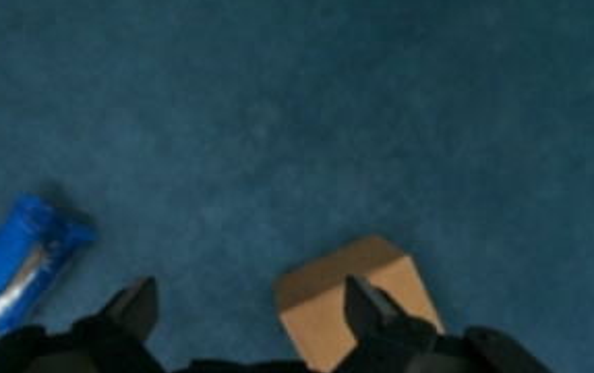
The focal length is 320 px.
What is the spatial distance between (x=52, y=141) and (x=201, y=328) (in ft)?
0.632

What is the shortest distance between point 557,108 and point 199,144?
0.840 feet

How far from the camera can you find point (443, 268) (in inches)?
10.81

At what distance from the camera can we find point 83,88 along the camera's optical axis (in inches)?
8.73

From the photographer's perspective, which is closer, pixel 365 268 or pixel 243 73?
pixel 365 268

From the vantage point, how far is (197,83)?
0.769ft

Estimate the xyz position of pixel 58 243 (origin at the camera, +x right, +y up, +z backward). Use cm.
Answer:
(-17.9, -4.2, -20.4)

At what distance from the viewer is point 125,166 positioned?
23.1 centimetres

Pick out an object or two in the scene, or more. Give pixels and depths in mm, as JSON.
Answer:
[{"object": "blue packet", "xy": [40, 260], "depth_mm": 196}]

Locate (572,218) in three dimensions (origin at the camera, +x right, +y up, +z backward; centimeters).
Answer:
(19.8, -2.8, -28.4)

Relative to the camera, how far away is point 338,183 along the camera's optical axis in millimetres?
256

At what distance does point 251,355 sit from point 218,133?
188mm

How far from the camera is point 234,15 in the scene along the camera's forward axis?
0.771 feet

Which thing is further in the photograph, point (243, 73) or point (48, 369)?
point (243, 73)

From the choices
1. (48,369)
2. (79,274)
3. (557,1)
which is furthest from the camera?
(557,1)

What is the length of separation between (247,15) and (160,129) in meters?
0.101

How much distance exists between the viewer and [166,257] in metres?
0.241

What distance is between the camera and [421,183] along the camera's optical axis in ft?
0.870
